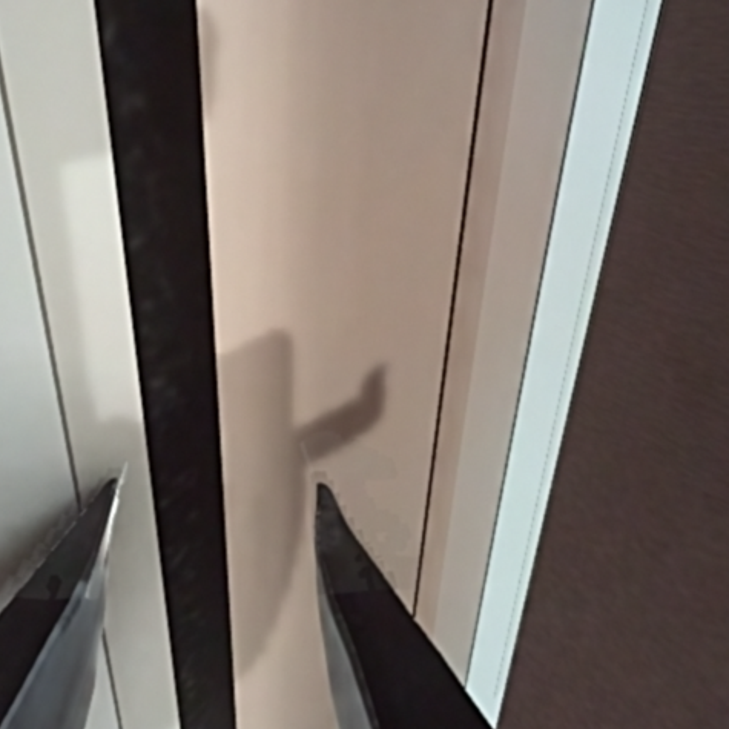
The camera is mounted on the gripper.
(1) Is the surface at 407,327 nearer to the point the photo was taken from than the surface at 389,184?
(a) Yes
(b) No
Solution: b
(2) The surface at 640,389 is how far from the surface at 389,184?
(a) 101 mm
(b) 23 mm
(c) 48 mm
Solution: a
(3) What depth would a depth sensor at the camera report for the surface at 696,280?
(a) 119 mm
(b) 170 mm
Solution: b
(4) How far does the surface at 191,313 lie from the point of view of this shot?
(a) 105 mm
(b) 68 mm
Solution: a
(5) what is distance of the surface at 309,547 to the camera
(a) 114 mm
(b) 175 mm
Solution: b
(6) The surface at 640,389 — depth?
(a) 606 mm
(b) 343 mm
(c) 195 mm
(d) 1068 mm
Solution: c
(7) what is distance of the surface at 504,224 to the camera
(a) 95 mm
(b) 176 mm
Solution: b
